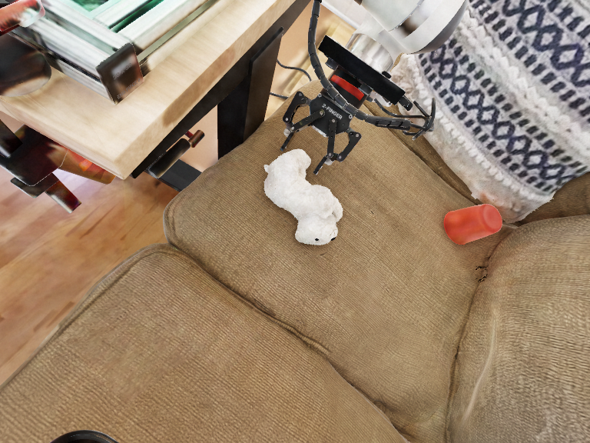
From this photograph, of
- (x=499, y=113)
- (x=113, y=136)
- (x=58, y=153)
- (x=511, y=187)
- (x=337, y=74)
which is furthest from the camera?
(x=511, y=187)

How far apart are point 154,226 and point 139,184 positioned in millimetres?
167

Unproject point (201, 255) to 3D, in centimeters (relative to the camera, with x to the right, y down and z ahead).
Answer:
(-16.1, 5.9, 47.9)

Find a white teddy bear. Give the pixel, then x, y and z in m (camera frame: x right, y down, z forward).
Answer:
(315, 204), at (0.034, -0.028, 0.462)

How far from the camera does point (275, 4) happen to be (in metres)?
0.352

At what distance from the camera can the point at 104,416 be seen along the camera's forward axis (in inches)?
13.77

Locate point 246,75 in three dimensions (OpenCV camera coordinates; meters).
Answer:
(-0.072, -0.216, 0.410)

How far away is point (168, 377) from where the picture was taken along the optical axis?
38.2 cm

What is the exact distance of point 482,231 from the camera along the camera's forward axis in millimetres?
550

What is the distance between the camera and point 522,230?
0.587 meters

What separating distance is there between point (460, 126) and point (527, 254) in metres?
0.291

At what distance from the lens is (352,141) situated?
1.617 feet

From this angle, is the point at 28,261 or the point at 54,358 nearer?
the point at 54,358

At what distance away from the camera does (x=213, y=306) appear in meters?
0.433

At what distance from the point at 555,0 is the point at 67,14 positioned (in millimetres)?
643

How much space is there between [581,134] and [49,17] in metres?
0.760

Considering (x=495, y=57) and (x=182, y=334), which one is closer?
(x=182, y=334)

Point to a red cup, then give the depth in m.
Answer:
[483, 220], 0.541 m

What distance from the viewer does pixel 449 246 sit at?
60.2 cm
